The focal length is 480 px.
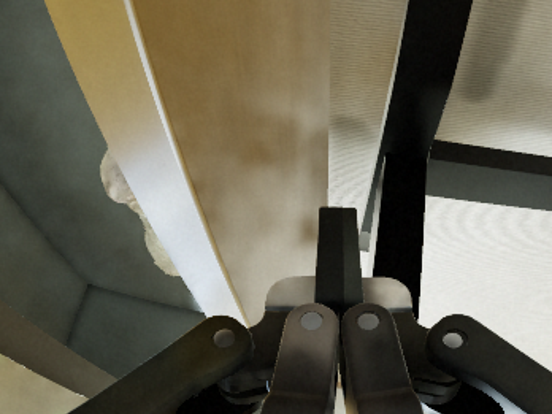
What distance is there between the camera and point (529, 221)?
90.5cm

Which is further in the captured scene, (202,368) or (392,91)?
(392,91)

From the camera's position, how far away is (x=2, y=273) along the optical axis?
23.51 inches

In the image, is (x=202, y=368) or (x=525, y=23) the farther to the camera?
(x=525, y=23)

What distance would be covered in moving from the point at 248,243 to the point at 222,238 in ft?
0.095

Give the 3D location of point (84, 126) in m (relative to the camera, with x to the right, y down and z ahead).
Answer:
(-0.175, -0.067, 0.410)

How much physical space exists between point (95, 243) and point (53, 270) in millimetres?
140

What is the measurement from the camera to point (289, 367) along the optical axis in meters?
0.096

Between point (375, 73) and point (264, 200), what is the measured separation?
21.86 inches

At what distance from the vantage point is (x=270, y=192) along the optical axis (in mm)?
172

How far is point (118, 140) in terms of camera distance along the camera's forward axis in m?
0.095

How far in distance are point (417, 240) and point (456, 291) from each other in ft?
2.587

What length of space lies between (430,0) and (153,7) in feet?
1.469

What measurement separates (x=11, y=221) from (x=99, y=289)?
258 millimetres

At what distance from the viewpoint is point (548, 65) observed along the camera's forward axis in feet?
1.885

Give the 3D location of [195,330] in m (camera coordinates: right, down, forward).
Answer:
(-0.018, 0.028, 0.104)

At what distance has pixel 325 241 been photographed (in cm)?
12.7

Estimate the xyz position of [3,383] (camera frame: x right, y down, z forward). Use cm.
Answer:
(-23.2, 15.9, 35.2)

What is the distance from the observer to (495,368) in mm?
89

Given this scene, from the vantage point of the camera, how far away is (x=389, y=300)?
11.3cm
